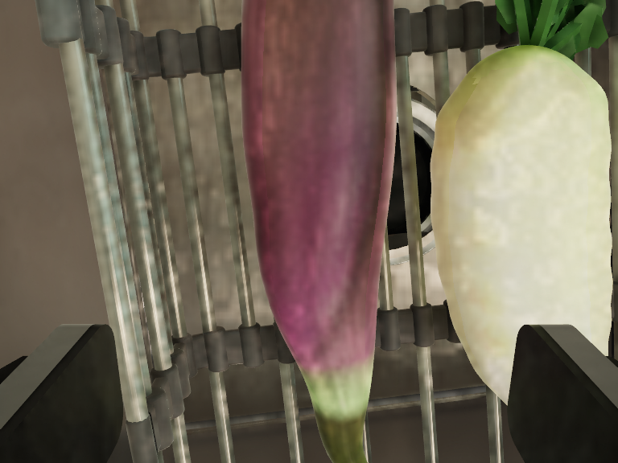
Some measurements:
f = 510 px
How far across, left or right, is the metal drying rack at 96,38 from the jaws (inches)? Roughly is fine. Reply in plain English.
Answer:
The left/right displacement of the metal drying rack at 96,38 relative to the tool tip is 2 in to the left.
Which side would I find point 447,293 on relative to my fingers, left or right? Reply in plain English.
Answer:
To center on point 447,293, the arm must translate right.
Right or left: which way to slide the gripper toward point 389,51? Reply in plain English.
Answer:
To center on point 389,51, the arm must translate right.
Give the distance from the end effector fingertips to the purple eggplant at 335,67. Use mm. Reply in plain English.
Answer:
The separation between the fingertips and the purple eggplant at 335,67 measures 91 mm.
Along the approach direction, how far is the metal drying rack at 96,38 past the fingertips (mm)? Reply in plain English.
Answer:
In the pointing direction, the distance still to close between the jaws and the metal drying rack at 96,38 is 67 mm.
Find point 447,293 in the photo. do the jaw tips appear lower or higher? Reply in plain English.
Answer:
The jaw tips are lower in the photo.
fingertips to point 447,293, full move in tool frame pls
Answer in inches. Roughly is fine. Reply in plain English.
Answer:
In the end effector's own frame, reaching point 447,293 takes a move of 2 in to the right, 1 in down and 3 in forward.
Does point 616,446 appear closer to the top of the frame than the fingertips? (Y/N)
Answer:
N.
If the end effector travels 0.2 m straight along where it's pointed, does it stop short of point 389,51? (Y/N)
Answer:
N
